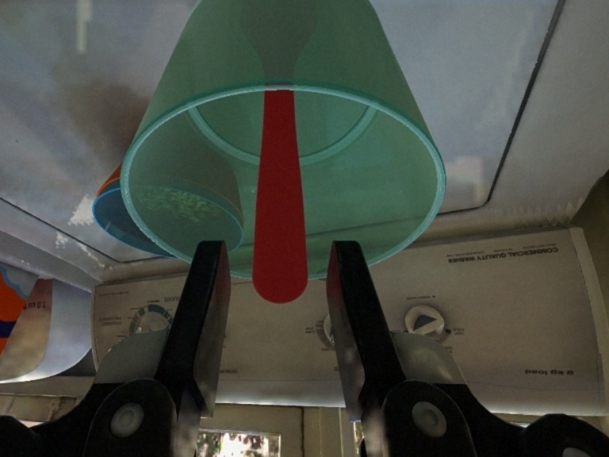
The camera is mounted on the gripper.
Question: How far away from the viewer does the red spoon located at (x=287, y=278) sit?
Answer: 112 millimeters

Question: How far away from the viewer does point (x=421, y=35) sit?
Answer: 181 millimeters

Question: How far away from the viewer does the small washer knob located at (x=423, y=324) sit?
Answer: 340 millimeters

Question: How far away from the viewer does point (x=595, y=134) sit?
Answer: 257 millimeters

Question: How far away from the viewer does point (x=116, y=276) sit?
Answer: 474 millimeters

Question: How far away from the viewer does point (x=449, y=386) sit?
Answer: 56 millimeters

